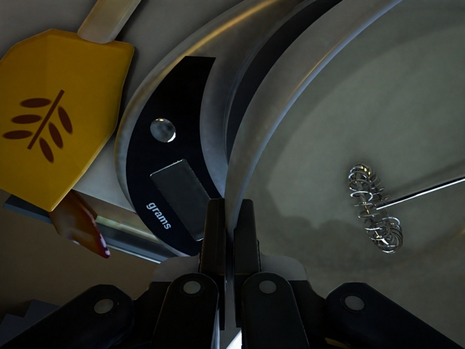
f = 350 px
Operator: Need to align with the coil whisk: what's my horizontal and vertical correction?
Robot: The offset is 8.8 cm right and 0.2 cm up.
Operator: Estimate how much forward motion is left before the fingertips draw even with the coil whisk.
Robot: 2.3 cm in the pointing direction.
